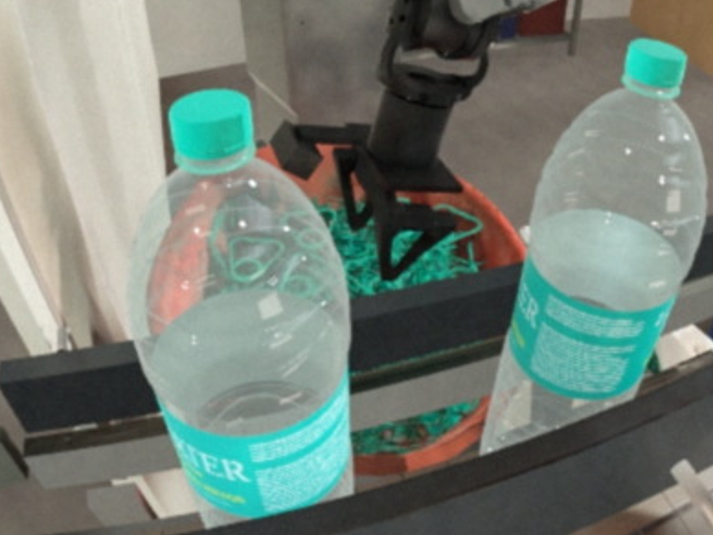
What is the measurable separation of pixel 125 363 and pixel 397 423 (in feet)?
0.89

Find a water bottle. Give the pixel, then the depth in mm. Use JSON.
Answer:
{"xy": [239, 357], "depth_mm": 224}

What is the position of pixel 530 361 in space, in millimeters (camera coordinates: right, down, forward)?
(103, 57, 363)

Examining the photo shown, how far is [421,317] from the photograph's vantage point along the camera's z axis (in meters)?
0.40

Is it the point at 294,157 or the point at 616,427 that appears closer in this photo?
the point at 616,427

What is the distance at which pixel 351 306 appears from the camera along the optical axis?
15.45 inches

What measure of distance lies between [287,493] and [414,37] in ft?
1.00

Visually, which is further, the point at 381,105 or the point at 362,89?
the point at 362,89

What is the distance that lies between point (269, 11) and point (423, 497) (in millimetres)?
655

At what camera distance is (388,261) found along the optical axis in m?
0.51

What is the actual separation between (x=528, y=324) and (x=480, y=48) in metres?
0.20

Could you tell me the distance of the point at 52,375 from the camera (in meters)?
0.34

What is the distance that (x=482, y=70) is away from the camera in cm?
45.6

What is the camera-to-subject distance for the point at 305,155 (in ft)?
1.47

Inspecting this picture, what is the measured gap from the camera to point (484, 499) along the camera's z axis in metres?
0.30

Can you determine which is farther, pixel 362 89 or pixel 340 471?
pixel 362 89

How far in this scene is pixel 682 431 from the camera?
0.34m

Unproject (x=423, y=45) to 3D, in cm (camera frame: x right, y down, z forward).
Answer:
(4.7, -15.5, 41.9)
